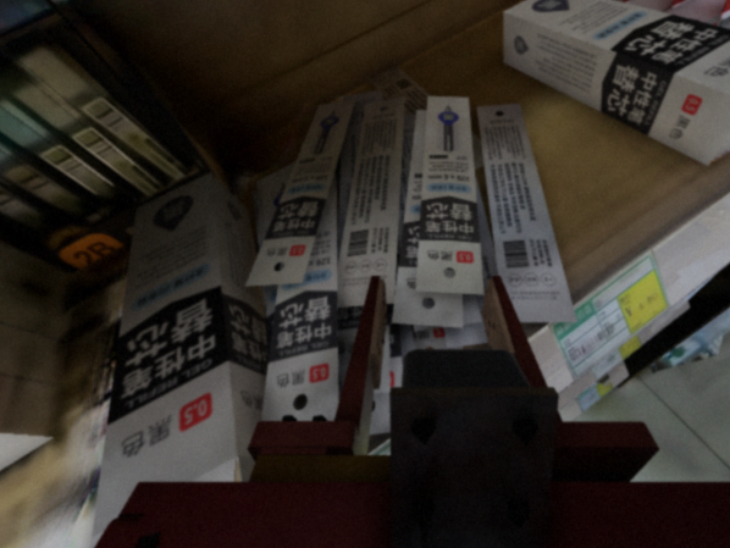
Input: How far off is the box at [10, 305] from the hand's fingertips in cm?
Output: approx. 24.0 cm
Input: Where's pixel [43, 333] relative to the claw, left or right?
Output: left
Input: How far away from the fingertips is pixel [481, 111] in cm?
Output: approx. 18.4 cm
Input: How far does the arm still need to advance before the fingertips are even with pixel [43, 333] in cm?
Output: approx. 1.9 cm
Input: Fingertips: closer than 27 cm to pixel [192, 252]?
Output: yep
